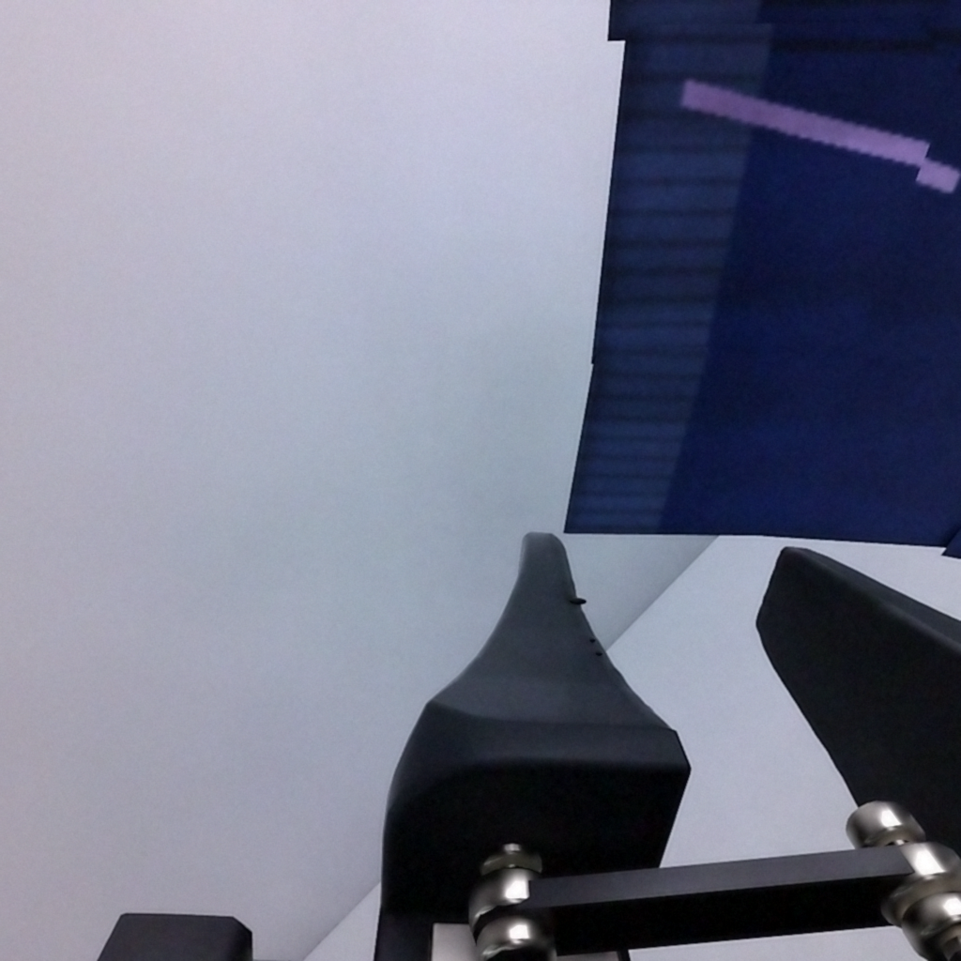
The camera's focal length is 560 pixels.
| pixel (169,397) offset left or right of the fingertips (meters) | left: 0.28 |
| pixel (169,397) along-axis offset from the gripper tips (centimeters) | 33 |
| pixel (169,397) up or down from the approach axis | down |
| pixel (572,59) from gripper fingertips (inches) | 17 |
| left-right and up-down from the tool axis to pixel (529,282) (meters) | right: 0.01, up: 0.03 |
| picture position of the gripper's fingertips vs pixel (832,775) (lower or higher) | higher |
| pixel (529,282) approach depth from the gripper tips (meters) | 0.39 |
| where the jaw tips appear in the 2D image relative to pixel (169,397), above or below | below |
